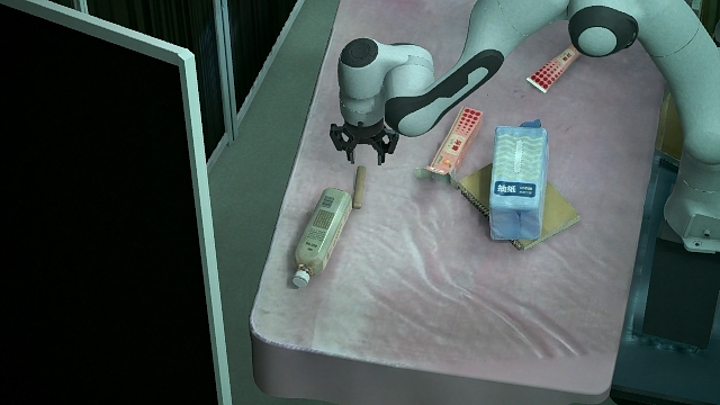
**I'd like the distance from the camera to the blue tissue pack. (Unit: cm) A rough figure will do.**
427 cm

**I'd like the distance from the camera to the brown notebook @ (x=556, y=221). (Unit: cm) A rough figure will do.**
433 cm

**I'd like the distance from the camera to the brown wooden stick. (Unit: cm) A rough figure will do.**
438 cm

**I'd like the distance from the camera to the drink bottle @ (x=309, y=243). (Unit: cm) A rough figure will do.**
425 cm

**I'd like the distance from the camera to the pink toothpaste tube. (Unit: cm) A rough figure will do.**
457 cm

**Would the drink bottle @ (x=309, y=243) make it through a 4 cm-wide passage? Reply YES or NO.**
NO

